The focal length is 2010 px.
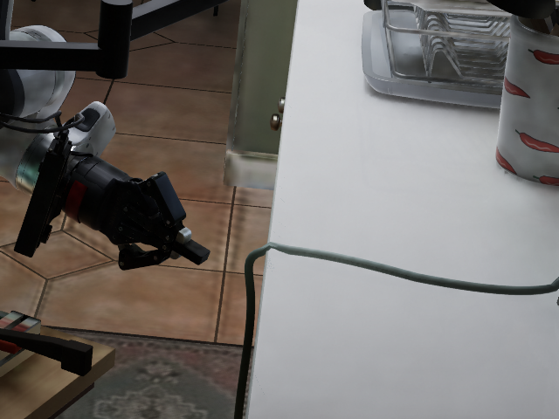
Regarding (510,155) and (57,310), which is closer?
(510,155)

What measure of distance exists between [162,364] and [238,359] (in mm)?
151

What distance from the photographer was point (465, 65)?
99.79 inches

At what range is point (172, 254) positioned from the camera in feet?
7.383

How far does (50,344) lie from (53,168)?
0.640ft

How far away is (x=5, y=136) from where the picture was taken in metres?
2.274

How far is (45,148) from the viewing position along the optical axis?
2259 millimetres

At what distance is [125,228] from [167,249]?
0.180 ft

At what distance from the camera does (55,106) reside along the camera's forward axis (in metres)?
2.303

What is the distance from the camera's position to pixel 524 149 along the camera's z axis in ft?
7.397

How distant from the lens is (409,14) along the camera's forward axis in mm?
2787

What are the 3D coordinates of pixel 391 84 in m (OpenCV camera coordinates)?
(0.138, -0.154, 2.467)

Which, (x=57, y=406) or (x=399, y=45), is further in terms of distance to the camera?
(x=399, y=45)

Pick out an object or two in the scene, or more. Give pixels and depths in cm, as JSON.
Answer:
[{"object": "metal dish drying rack", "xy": [441, 19], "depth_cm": 263.6}]

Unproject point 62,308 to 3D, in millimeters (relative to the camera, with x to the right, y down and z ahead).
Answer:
(-433, 198, 4017)

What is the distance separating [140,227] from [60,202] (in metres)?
0.093

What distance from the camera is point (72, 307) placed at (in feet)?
13.205

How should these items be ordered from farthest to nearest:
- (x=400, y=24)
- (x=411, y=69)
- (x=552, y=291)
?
(x=400, y=24) > (x=411, y=69) > (x=552, y=291)
